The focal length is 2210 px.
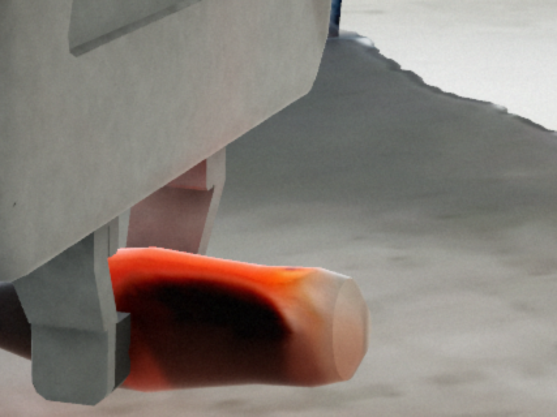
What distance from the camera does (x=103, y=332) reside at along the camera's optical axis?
1.571 ft

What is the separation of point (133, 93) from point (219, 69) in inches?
2.10

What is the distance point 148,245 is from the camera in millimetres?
534

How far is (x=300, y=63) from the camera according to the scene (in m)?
0.563

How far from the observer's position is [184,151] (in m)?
0.487

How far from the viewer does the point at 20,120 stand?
40.2 cm

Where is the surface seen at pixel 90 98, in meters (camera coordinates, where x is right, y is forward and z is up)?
(-0.037, 0.432, 0.022)

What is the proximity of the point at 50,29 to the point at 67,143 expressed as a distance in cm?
2.5

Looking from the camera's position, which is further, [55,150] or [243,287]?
[243,287]

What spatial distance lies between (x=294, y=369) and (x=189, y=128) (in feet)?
0.190

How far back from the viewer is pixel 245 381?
0.495 m

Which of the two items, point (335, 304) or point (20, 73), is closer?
point (20, 73)

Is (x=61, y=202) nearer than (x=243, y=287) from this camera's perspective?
Yes

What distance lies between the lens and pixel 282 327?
19.05 inches

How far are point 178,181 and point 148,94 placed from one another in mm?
70

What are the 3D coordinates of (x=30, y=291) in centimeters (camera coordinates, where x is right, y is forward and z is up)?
(-5.3, 47.5, -1.8)

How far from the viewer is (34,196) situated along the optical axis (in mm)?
411
